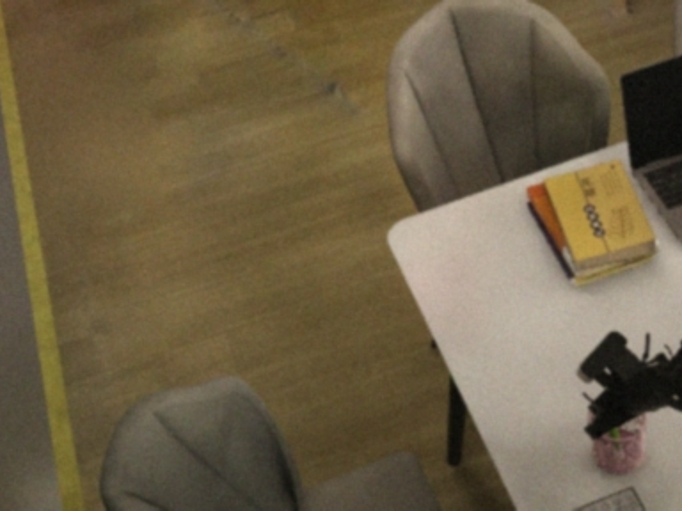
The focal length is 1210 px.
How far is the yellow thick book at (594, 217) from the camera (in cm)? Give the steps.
True size ≈ 14.7 cm
Edges: (559, 231), (639, 200)
Apparent size = √((639 - 559)² + (231 - 200)²) = 86 px
Distance = focal length · true size / apparent size = 1210 · 14.7 / 86 = 206.8 cm
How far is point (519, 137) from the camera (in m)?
2.476
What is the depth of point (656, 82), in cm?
211.3
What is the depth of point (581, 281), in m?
2.036
